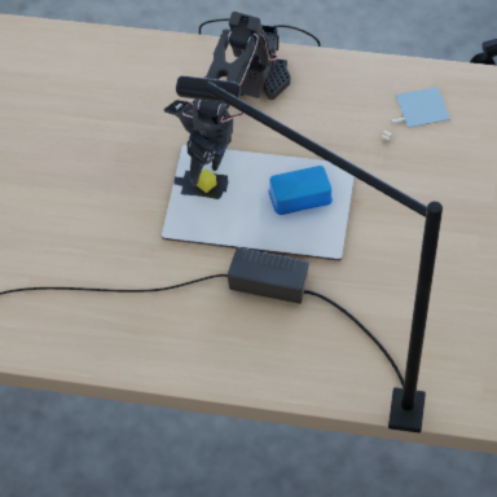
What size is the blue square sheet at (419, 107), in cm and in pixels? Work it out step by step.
Actual span ≈ 7.4 cm
Opposite edges: (402, 111), (443, 103)
Span in the image = √((443 - 402)² + (111 - 103)²) = 42 px
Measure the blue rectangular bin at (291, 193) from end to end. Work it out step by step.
Actual span ≈ 10.4 cm
Opposite edges: (270, 196), (330, 183)
Span in the image = √((330 - 270)² + (196 - 183)²) = 61 px
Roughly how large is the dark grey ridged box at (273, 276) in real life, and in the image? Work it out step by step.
Actual span ≈ 12.6 cm
Opposite edges: (229, 267), (306, 283)
Span in the image = √((306 - 229)² + (283 - 267)²) = 79 px
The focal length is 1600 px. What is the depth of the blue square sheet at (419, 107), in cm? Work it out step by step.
Distance from the camera = focal length × actual span / span in the image = 1600 × 7.4 / 42 = 281.9 cm
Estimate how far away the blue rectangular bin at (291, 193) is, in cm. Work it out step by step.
Distance from the camera = focal length × actual span / span in the image = 1600 × 10.4 / 61 = 272.8 cm
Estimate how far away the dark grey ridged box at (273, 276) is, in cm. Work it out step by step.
Distance from the camera = focal length × actual span / span in the image = 1600 × 12.6 / 79 = 255.2 cm
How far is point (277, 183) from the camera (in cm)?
267.1
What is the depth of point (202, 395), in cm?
248.9
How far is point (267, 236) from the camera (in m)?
2.65
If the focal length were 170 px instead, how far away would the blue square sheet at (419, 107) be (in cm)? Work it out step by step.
Distance from the camera = focal length × actual span / span in the image = 170 × 7.4 / 42 = 30.0 cm
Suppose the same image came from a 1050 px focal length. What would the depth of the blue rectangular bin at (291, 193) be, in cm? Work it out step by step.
Distance from the camera = focal length × actual span / span in the image = 1050 × 10.4 / 61 = 179.0 cm
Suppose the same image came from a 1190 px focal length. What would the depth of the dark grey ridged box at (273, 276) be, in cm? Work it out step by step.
Distance from the camera = focal length × actual span / span in the image = 1190 × 12.6 / 79 = 189.8 cm
